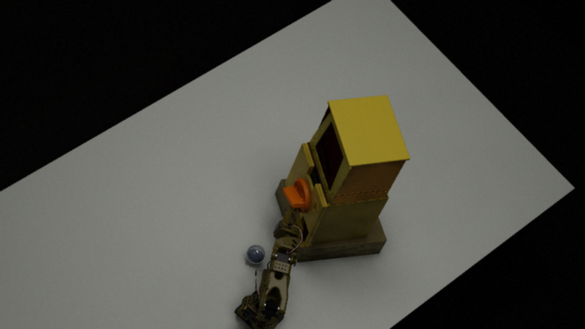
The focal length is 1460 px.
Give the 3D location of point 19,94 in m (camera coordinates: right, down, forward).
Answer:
(-0.902, -0.233, 4.829)

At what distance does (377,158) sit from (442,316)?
4.507 feet

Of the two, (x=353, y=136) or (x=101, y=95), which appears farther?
(x=101, y=95)

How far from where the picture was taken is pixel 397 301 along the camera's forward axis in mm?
3864

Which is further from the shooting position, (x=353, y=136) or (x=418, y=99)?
(x=418, y=99)

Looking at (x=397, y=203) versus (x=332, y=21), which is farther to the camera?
(x=332, y=21)

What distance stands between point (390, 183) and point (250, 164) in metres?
0.504

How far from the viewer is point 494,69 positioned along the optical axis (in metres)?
5.374

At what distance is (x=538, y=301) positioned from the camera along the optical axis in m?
4.875

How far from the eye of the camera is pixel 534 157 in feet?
13.883

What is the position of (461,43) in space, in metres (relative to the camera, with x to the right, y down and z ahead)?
(0.627, -0.446, 5.404)

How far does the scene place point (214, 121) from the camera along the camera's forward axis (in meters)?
4.033

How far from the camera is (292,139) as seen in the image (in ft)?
13.327

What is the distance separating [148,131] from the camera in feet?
13.006

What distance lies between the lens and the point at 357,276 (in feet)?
12.713

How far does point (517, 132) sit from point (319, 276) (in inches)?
32.26

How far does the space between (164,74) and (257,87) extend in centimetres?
94.8
